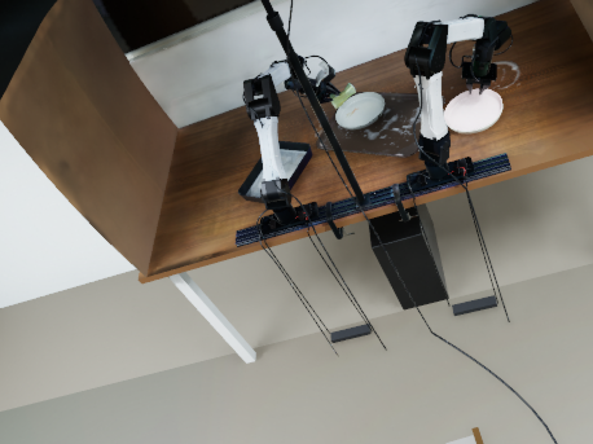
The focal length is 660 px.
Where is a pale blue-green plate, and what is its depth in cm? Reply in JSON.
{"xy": [373, 108], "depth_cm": 236.3}
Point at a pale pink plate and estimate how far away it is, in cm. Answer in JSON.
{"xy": [458, 113], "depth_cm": 215.6}
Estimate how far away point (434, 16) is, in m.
2.435
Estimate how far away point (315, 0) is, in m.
2.391
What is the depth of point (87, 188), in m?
2.104
